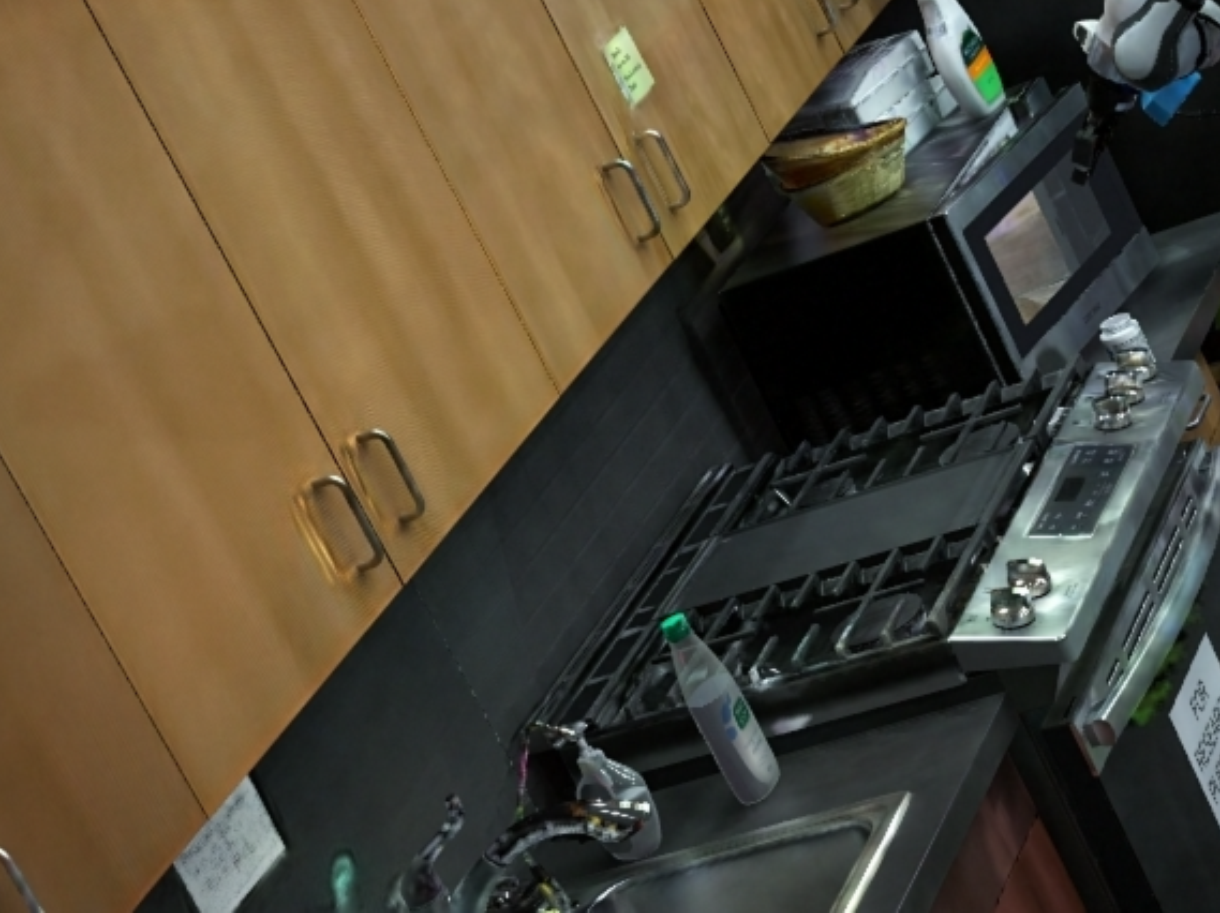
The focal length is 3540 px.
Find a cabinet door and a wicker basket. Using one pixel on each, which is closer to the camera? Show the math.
Cabinet door: pixel (224, 451), depth: about 337.7 cm
Wicker basket: pixel (807, 146), depth: about 497.5 cm
Depths: 337.7 < 497.5
Closer: cabinet door
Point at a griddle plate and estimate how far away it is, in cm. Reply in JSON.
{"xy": [873, 519], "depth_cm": 437.7}
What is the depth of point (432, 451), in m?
3.692
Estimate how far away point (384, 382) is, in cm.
365.3
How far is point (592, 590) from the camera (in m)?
4.491
